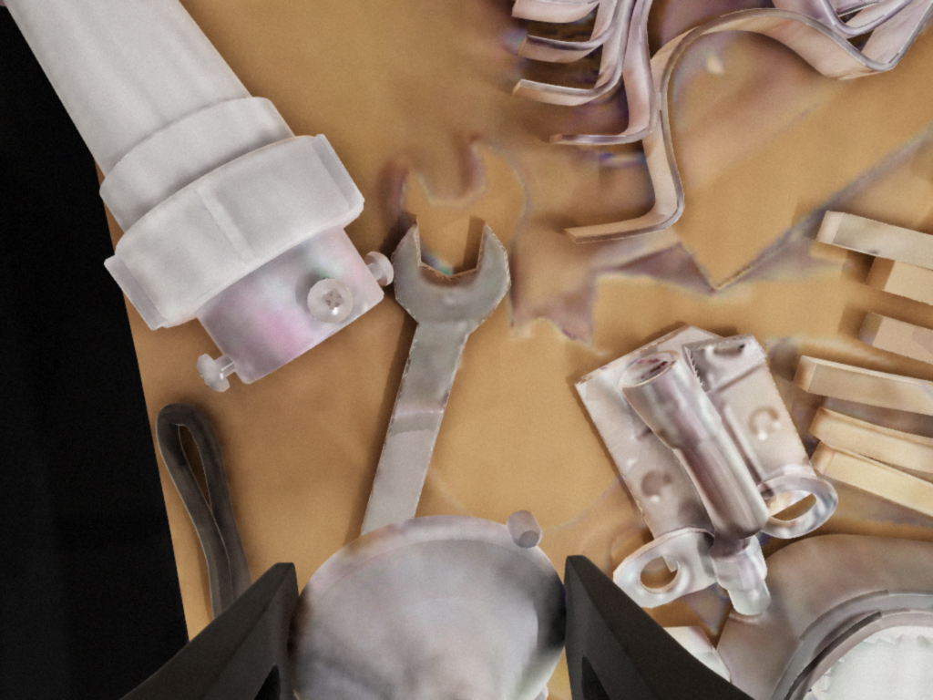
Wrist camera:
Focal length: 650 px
### Lateral shift needed to align the end effector with the plastic pipe fitting at x=203, y=166 in centimetres? Just the number. Use signs: + is right.
-3.1

### Lateral shift needed to align the end effector with the metal bolt latch in centimetres? Just the number. Positive means right.
+5.4

### Lateral shift needed to align the end effector with the curved strip at x=827, y=58 in centimetres? Just the number. Positive means right.
+7.3

### Lateral shift needed to align the end effector with the wooden block at x=816, y=382 in centimetres? Just the number. Positive means right.
+8.1

### How far in front of the tool tip does the metal bolt latch sit along the tool axis, ignoring sideways offset in centimetres? Just the number.
2.8

### How far would my fingertips travel in a straight line to get to the steel wrench in centimetres? Just the number.
5.2

